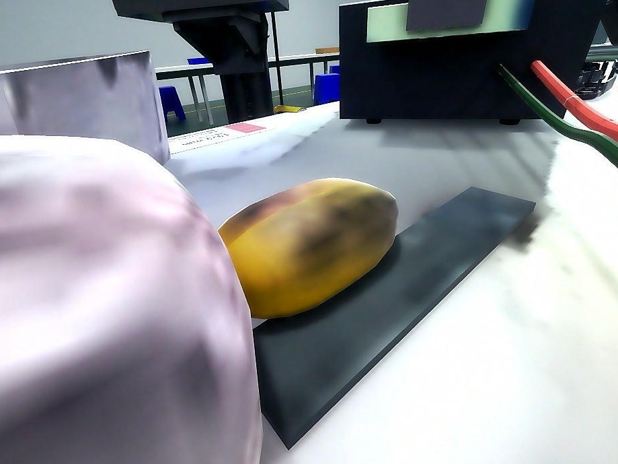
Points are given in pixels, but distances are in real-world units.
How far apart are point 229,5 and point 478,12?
0.57 meters

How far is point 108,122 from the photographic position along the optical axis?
0.12 m

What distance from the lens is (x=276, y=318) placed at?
0.07 m

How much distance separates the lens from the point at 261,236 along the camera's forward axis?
2.56 inches

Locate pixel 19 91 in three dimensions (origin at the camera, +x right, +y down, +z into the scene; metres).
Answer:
(-0.076, -0.037, 0.076)

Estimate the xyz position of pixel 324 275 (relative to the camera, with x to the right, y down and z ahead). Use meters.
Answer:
(0.004, 0.010, 0.066)

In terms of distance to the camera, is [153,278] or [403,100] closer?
[153,278]

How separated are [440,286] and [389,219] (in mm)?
21

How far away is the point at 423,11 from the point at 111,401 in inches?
7.69

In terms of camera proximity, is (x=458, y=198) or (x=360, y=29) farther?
(x=360, y=29)

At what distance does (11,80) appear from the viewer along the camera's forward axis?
0.07m

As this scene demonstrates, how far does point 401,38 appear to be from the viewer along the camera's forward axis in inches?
6.42

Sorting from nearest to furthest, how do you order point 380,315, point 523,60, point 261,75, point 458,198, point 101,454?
point 101,454 → point 380,315 → point 458,198 → point 523,60 → point 261,75

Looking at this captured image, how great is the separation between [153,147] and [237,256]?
0.14 metres

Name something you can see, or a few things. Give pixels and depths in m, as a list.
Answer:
- dark grey flat slab (411, 280): 0.078 m

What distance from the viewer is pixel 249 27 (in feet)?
2.27

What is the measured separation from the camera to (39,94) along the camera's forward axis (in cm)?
8.2

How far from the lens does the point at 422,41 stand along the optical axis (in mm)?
195
